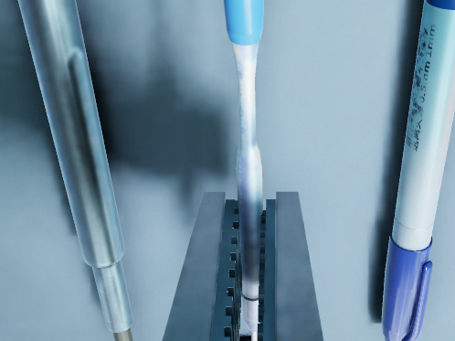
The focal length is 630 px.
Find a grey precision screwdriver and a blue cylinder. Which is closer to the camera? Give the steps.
Grey precision screwdriver: pixel (83, 157), depth: about 14.3 cm
Blue cylinder: pixel (406, 279), depth: about 16.5 cm
Compare the depths: 14.3 < 16.5
Closer to the camera: grey precision screwdriver
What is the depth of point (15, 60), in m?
0.141
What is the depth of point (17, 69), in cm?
14.3
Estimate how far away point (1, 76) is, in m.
0.144
